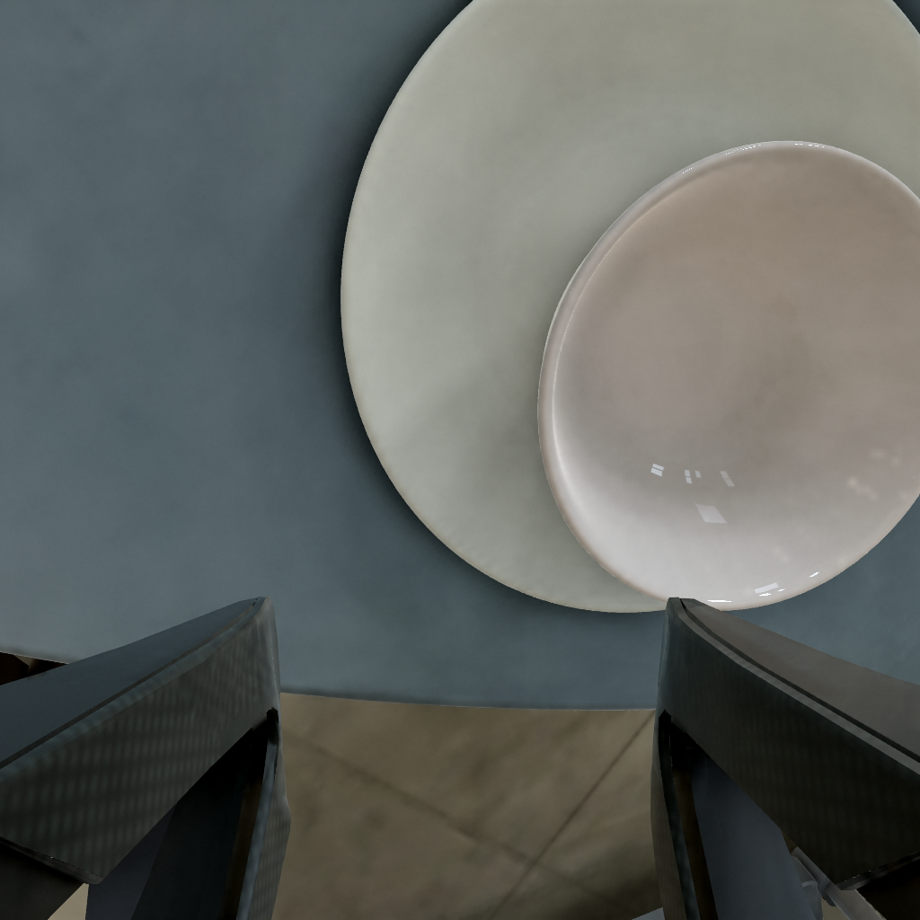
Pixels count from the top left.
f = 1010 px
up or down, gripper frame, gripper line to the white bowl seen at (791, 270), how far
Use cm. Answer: up 0.3 centimetres
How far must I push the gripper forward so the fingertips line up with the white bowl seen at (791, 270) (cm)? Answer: 18.1 centimetres
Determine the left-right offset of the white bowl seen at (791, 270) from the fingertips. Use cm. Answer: right 8.8 centimetres
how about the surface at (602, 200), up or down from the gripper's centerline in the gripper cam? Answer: up
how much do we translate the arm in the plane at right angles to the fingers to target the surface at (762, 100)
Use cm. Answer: right 8.1 centimetres; up 4.5 centimetres
